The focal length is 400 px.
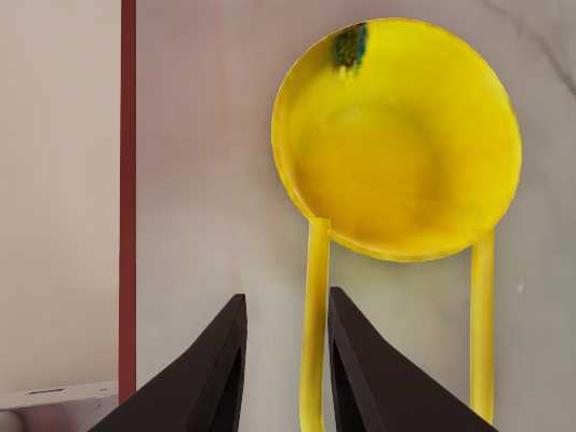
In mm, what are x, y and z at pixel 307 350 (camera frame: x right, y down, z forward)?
(6, 39, 113)

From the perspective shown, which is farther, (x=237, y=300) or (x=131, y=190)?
(x=131, y=190)

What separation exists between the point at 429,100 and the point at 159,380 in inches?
5.64

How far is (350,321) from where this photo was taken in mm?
87

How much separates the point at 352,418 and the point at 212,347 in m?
0.039

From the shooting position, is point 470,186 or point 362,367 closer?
point 362,367

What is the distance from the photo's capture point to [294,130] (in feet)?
0.504

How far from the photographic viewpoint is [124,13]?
0.180 m

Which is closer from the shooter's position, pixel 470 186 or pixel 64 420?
pixel 470 186

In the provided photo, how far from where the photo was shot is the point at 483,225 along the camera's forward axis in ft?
0.411

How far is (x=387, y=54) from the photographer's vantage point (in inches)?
5.88

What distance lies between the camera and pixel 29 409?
0.782 m

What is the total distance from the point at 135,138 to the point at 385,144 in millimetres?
106

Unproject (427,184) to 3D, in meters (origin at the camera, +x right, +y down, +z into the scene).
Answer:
(0.059, -0.014, 0.165)

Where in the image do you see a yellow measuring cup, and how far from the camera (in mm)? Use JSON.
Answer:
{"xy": [344, 132], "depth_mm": 169}

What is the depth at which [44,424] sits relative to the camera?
0.777 meters

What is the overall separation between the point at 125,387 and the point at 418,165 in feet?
0.474

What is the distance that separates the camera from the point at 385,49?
14.7cm
